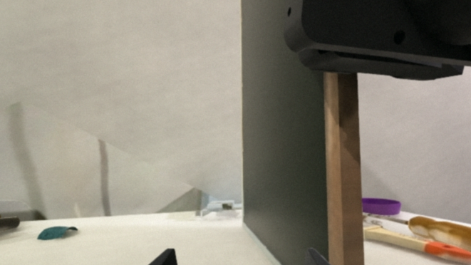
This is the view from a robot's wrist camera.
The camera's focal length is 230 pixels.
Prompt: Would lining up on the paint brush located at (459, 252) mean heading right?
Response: yes

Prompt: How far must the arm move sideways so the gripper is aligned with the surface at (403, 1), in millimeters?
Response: right 47 mm

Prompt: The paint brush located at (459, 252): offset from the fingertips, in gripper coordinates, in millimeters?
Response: right 201 mm, down 89 mm and forward 87 mm

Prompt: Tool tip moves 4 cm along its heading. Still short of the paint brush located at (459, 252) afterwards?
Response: yes

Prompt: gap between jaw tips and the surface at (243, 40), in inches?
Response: approx. 13.3 in

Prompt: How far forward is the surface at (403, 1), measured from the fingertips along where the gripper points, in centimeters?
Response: approx. 0.6 cm

